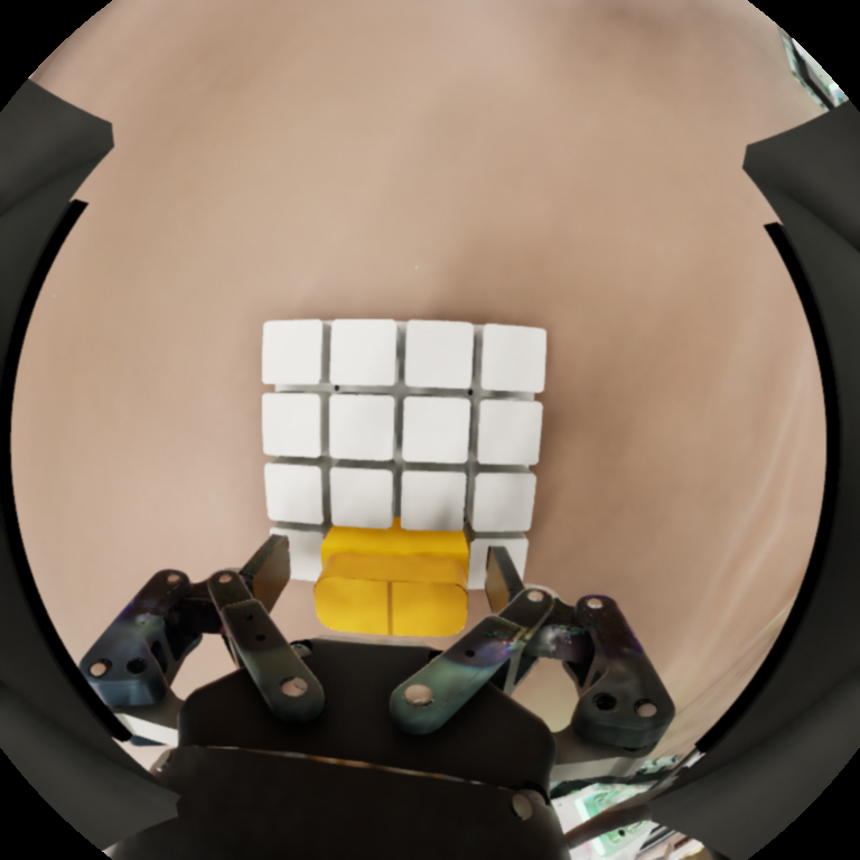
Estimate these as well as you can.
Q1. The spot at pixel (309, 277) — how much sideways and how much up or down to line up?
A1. 1.7 in left, 5.1 in up

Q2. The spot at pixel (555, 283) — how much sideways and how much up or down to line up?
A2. 3.2 in right, 5.0 in up

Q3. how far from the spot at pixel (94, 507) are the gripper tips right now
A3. 9.0 in

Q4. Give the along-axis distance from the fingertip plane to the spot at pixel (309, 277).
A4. 1.1 in

